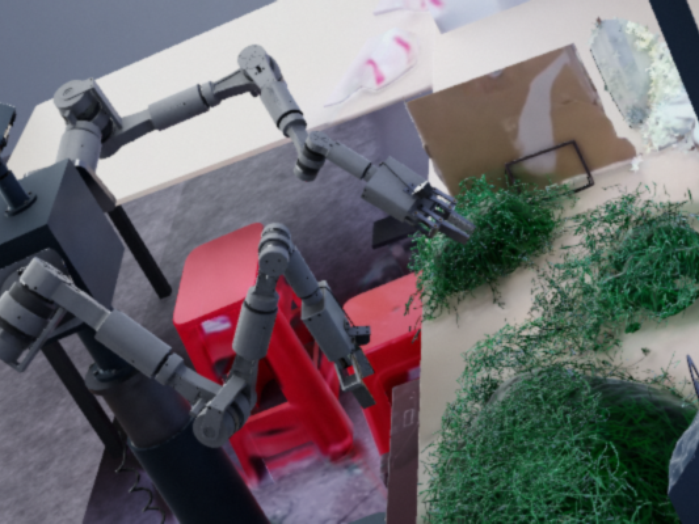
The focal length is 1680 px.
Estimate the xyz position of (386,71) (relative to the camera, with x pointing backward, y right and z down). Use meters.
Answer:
(-4.364, 0.095, -0.495)

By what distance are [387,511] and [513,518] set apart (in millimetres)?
824

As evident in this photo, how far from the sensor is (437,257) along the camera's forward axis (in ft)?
11.012

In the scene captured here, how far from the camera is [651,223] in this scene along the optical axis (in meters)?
3.010

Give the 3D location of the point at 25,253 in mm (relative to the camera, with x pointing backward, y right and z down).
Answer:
(-2967, -570, -15)

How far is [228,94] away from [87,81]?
28.4 centimetres

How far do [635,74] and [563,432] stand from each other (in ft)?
3.847

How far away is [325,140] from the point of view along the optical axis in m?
3.179

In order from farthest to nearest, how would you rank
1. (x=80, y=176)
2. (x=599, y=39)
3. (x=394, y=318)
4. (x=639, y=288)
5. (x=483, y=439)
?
(x=394, y=318) > (x=599, y=39) > (x=80, y=176) > (x=639, y=288) > (x=483, y=439)

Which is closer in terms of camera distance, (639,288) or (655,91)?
(639,288)

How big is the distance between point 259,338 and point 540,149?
981mm

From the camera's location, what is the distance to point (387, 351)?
3.951 m

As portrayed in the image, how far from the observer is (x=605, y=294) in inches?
113.94

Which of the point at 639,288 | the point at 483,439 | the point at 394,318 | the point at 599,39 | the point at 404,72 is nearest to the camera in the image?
the point at 483,439

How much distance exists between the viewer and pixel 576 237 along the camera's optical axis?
3.254 meters

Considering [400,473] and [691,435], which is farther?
[400,473]

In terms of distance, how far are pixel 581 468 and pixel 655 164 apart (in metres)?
1.092

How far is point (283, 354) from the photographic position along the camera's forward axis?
172.97 inches

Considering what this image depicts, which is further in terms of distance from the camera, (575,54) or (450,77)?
(450,77)

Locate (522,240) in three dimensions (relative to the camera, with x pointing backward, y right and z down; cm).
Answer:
(-328.2, 33.8, -4.2)

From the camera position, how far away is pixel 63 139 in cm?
333.9

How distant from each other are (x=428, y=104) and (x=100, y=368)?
842 millimetres

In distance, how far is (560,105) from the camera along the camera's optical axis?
10.991ft
